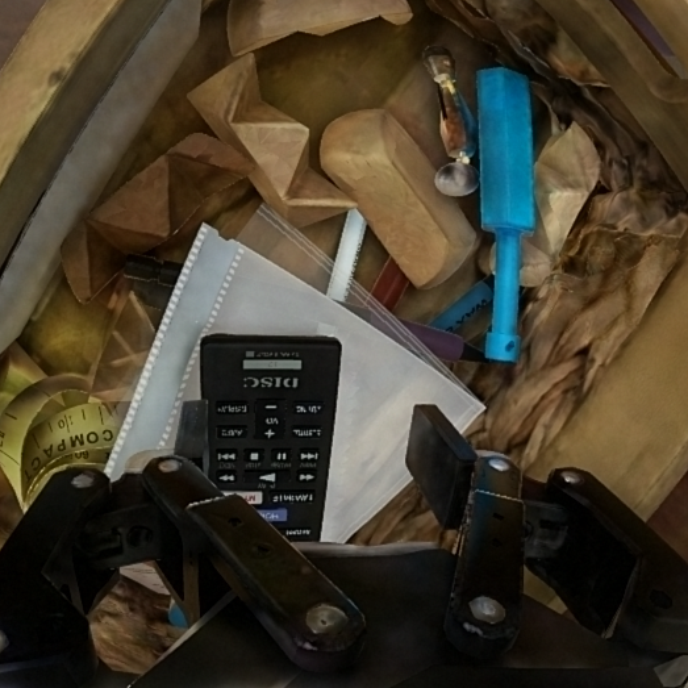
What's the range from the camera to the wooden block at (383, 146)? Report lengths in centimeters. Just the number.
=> 18.1
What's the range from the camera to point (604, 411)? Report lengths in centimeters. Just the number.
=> 17.9
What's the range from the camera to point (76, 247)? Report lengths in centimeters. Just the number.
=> 16.8
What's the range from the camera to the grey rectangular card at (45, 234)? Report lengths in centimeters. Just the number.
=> 13.5
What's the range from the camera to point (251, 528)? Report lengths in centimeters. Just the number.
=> 9.2
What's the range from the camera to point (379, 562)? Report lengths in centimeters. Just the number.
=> 9.8
